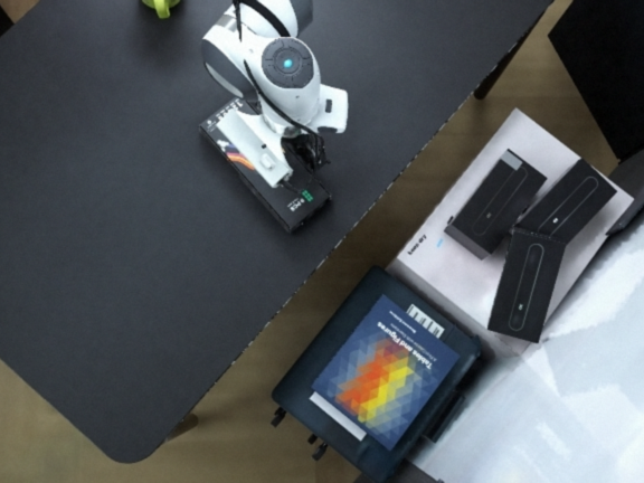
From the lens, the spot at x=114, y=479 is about 1.91 metres away.
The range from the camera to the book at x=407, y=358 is 1.48 metres.
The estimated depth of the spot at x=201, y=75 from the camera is 1.33 metres.
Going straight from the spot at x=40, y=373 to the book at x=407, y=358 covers 0.69 metres.
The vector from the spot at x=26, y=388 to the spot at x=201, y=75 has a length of 1.07 metres.
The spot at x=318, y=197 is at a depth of 1.26 metres.
